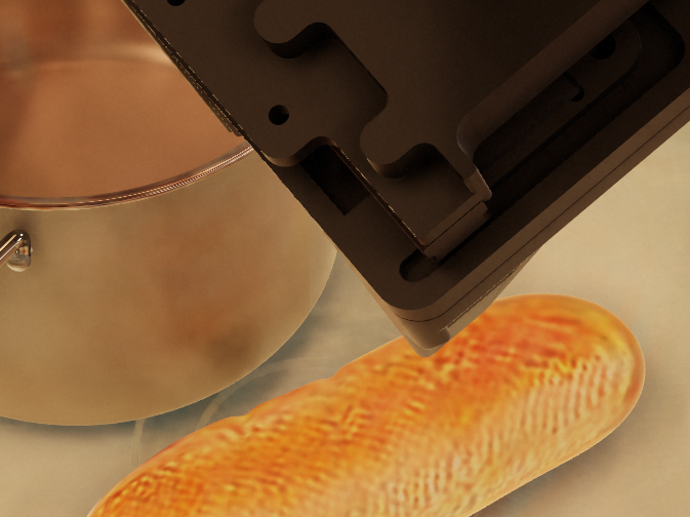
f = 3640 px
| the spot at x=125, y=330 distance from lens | 60.3 centimetres |
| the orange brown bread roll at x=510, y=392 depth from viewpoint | 59.9 centimetres |
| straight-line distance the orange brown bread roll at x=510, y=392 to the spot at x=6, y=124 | 12.2 centimetres |
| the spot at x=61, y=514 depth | 61.7 centimetres |
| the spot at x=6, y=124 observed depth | 66.8 centimetres |
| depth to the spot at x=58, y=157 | 66.3 centimetres |
